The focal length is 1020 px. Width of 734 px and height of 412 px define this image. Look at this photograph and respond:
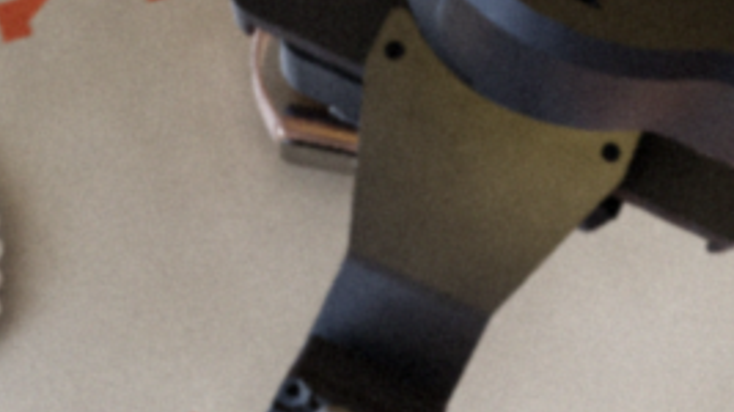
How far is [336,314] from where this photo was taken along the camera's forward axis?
0.539 feet

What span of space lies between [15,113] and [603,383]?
17.4 centimetres

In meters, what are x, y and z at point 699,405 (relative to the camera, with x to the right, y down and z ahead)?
(0.091, 0.055, 0.276)

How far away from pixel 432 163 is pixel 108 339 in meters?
0.138

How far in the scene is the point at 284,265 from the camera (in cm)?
27.8

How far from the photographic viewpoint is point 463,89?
0.551 feet

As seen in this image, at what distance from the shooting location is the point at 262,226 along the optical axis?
27.9 centimetres

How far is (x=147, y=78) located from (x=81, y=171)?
0.101 ft

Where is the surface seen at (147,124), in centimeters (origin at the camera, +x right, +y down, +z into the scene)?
(-5.9, -2.2, 28.3)

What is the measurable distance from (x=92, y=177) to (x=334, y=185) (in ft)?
0.210

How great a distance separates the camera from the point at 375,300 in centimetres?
16.3

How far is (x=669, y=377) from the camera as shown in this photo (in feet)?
0.908

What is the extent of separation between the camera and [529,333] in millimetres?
277

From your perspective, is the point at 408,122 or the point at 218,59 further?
the point at 218,59

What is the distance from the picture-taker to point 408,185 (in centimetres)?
16.5

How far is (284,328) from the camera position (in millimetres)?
274

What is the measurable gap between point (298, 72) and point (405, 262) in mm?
45

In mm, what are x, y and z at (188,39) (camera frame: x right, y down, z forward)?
(-50, -47, 288)

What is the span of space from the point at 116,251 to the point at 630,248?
140 mm
